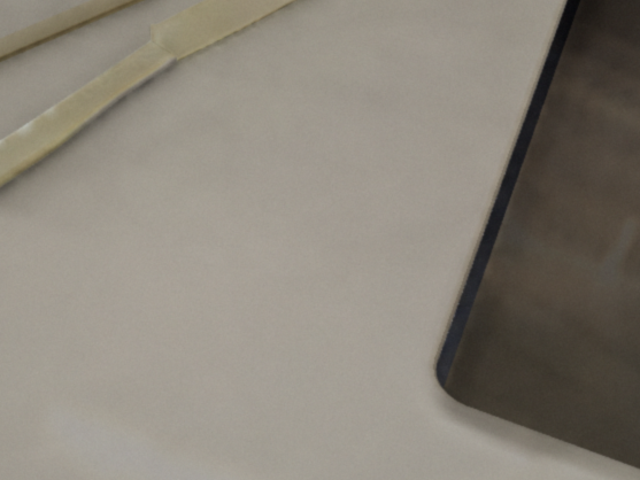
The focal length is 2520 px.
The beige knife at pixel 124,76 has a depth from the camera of 70.5 centimeters.
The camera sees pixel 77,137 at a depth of 69.1 centimeters.
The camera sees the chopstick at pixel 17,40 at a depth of 70.8 centimeters.
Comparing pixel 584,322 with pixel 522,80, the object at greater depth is pixel 584,322.
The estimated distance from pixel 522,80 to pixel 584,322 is 18.0 centimeters.
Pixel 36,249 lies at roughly 66.1 centimeters from the camera.
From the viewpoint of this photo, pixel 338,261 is 67.9 centimeters away.
